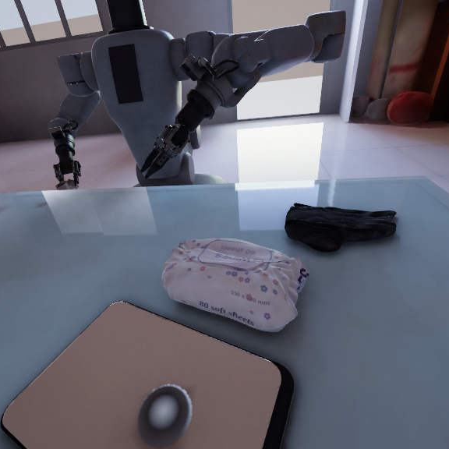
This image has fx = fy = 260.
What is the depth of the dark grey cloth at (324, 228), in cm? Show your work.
Actual size: about 17.8 cm
Edges: (284, 225), (393, 234)
Size in pixels = sqrt((393 - 284)^2 + (234 - 225)^2) = 109 px
Depth = focal length * actual size / size in pixels = 260 * 17.8 / 109 = 42.5 cm
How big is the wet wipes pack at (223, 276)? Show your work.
Actual size: about 17.1 cm
Edges: (167, 260), (297, 298)
Size in pixels = sqrt((297 - 167)^2 + (298 - 260)^2) = 135 px
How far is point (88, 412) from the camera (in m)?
0.253
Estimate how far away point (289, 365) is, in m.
0.280
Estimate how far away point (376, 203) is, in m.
0.539
